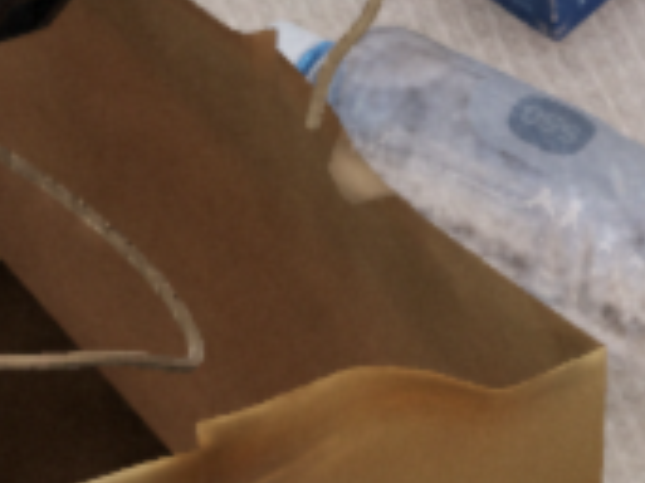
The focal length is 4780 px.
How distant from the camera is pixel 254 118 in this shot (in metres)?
1.158

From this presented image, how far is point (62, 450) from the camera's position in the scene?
4.544 feet

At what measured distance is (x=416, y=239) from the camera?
111.2cm

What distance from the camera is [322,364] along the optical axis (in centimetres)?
122.1

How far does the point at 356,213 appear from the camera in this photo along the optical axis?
113.8 centimetres

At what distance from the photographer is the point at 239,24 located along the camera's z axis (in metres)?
1.497

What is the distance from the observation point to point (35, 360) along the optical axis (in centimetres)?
106.9

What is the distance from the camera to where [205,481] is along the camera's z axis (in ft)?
3.465

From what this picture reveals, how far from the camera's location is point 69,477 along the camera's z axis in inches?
54.29
